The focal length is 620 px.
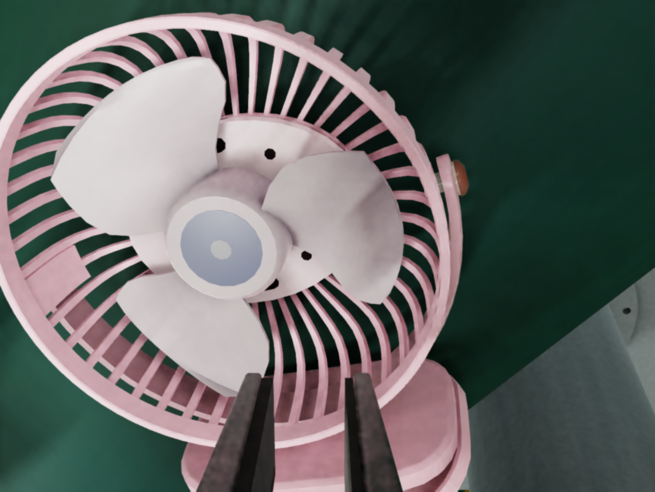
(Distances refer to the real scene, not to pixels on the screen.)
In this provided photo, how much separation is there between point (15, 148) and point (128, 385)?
133mm

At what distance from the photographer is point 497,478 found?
1.553 ft

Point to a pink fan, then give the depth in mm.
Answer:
(189, 187), 222 mm

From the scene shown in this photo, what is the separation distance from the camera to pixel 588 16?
0.723ft

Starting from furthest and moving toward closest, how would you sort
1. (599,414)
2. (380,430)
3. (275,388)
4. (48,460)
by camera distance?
1. (599,414)
2. (48,460)
3. (275,388)
4. (380,430)

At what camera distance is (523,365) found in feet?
0.956

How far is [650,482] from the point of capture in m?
0.428

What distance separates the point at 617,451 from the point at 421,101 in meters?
0.337

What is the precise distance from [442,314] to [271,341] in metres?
0.125

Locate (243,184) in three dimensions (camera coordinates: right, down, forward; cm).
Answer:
(-2.9, -2.1, 21.6)

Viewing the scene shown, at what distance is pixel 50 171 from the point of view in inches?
9.25

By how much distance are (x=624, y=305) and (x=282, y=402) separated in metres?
0.580

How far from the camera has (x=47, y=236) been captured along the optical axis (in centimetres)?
29.4

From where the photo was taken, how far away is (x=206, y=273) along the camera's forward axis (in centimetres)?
22.3

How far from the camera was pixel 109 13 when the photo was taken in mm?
243

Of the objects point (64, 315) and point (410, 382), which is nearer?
point (64, 315)

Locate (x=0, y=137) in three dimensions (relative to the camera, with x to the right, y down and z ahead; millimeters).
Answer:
(-102, -34, 194)

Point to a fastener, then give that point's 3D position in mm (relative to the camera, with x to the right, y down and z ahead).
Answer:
(464, 186), at (45, -20, 204)

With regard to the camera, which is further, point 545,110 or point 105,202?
point 545,110
